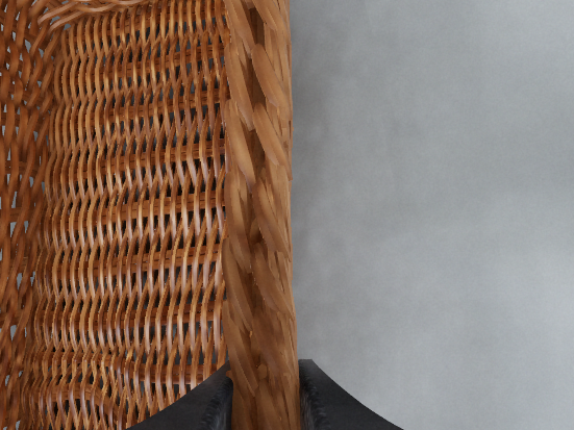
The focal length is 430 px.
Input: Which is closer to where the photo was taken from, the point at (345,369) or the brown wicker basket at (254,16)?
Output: the brown wicker basket at (254,16)
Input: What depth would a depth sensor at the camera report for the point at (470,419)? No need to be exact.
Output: 6 in
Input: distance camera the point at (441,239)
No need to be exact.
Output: 7 in
